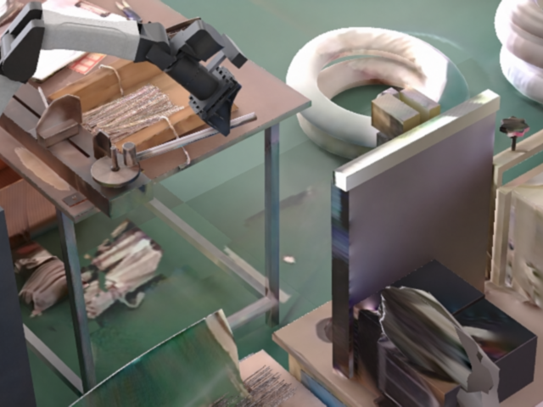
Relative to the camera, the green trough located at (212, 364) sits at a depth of 2.98 m.
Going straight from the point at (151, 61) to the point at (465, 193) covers 0.66 m.
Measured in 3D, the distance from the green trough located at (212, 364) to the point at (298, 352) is 0.16 m.
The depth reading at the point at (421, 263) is 2.88 m.
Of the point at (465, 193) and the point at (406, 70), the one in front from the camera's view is the point at (465, 193).
